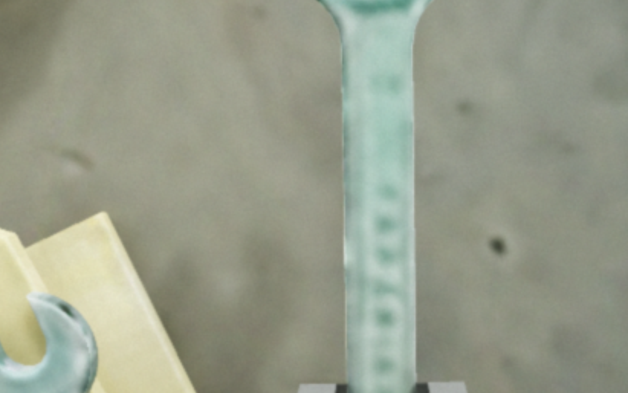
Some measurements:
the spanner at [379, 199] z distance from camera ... 15.2 centimeters
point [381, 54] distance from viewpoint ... 15.0 centimeters
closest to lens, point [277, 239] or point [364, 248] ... point [364, 248]
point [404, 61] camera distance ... 15.0 centimeters
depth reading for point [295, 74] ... 21.6 centimeters
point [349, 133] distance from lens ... 15.1 centimeters
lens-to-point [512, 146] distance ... 21.1 centimeters
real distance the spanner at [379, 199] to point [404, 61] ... 1.9 centimeters
